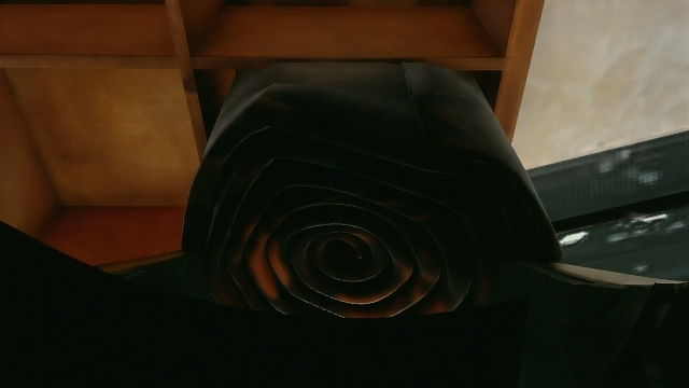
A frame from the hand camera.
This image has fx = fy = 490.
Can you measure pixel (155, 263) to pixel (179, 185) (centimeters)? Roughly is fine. 12cm
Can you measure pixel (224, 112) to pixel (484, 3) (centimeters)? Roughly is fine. 8cm
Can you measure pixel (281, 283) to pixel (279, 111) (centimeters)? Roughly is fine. 6cm
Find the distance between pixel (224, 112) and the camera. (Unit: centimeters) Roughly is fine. 12cm
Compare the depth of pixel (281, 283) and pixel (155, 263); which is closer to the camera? Pixel (155, 263)
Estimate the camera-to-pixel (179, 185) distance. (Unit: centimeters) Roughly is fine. 21cm
